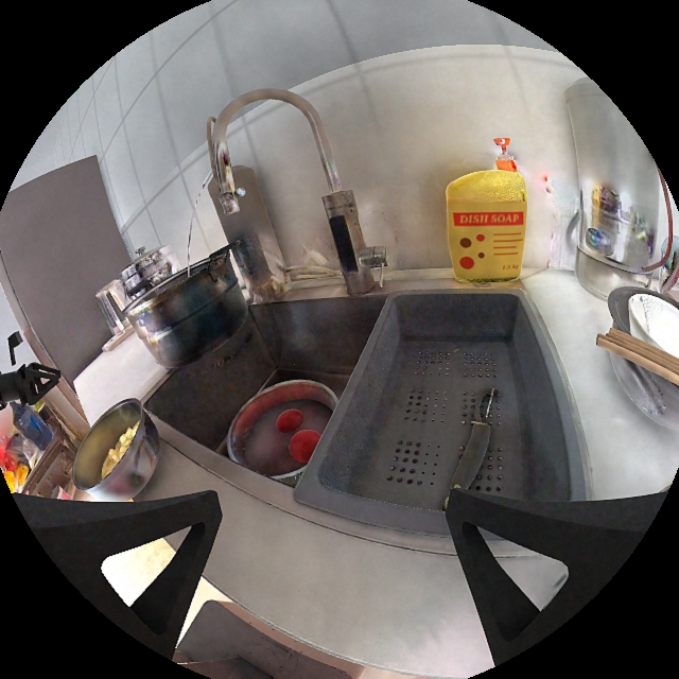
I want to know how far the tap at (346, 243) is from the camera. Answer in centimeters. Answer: Approximately 41.3 centimeters.
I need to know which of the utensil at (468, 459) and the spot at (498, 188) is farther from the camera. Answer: The spot at (498, 188).
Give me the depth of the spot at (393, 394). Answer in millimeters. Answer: Maybe 360 millimeters.
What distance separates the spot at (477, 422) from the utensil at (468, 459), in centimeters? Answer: I'd say 5.3 centimeters.
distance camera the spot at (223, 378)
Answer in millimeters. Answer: Approximately 537 millimeters.
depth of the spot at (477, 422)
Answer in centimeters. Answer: Its depth is about 25.7 centimeters.
